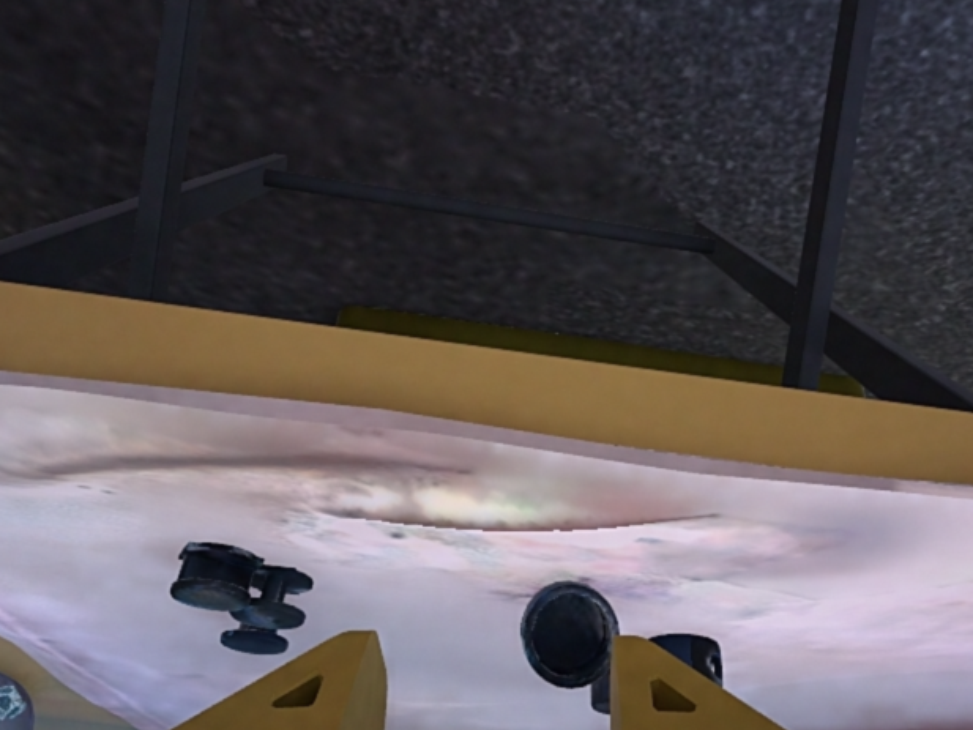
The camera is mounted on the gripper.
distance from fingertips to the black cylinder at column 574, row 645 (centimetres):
4.1
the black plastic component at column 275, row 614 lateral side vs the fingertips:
left
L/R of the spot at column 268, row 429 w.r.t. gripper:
left
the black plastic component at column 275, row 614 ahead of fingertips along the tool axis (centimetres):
2.5
